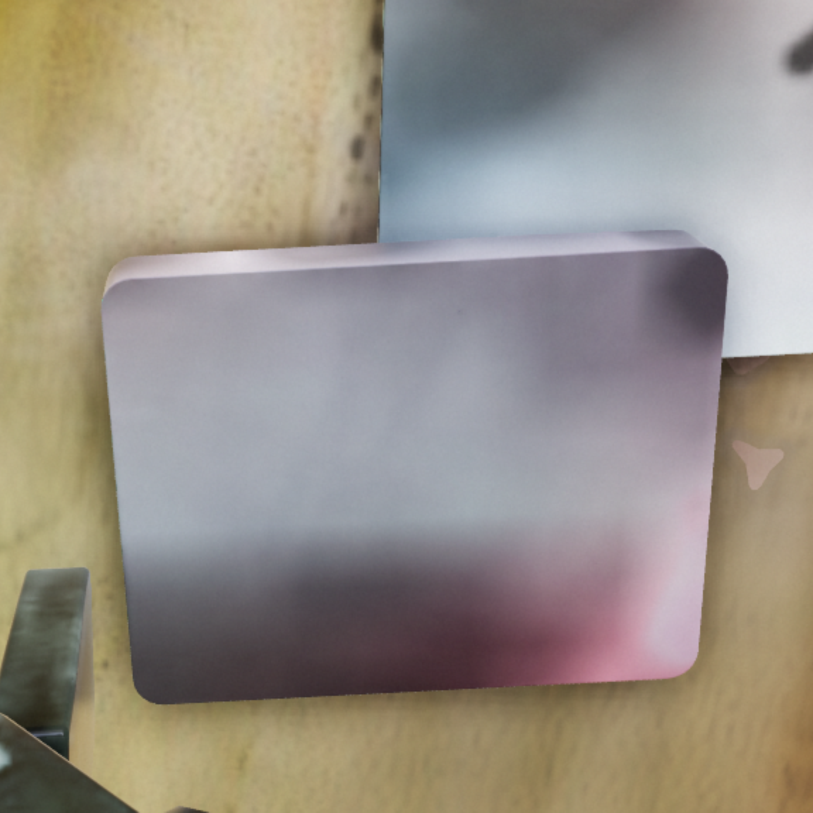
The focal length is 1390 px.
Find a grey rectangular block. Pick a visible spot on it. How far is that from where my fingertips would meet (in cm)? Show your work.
Where the fingertips would meet: pixel (439, 588), depth ≈ 17.1 cm
Grey rectangular block: pixel (491, 527), depth ≈ 17.9 cm
Ahead = object depth − fingertip depth = 17.9 − 17.1 = 0.8 cm
Right of the fingertips ≈ 0.8 cm
Down from the fingertips ≈ -0.7 cm
Straight-line distance = √(ahead² + right² + down²) = √(0.8² + 0.8² + (-0.7)²) = 1.3 cm
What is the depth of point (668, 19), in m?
0.166
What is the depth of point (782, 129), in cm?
16.9
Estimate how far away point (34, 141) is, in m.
0.176
